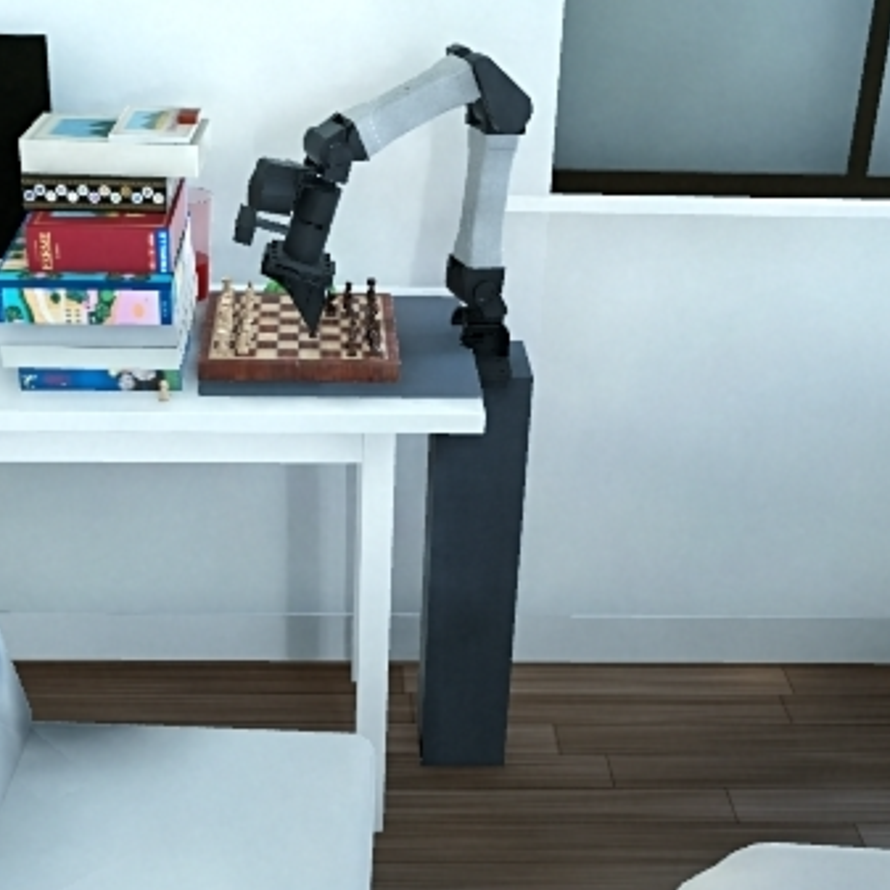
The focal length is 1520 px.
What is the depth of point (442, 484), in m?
2.308
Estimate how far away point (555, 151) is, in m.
2.450
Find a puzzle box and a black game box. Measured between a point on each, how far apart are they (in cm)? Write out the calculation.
Puzzle box: pixel (67, 297), depth ~ 198.9 cm
Black game box: pixel (146, 196), depth ~ 206.1 cm
Gap across the image ~ 17.1 cm
Depth gap = 206.1 - 198.9 = 7.2 cm
Distance = sqrt(gap across the image**2 + depth gap**2) = sqrt(17.1**2 + 7.2**2) = 18.6 cm
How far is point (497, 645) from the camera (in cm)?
244.4
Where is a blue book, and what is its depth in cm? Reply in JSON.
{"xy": [27, 378], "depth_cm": 207.6}
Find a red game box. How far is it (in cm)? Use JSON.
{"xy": [136, 233], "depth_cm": 201.7}
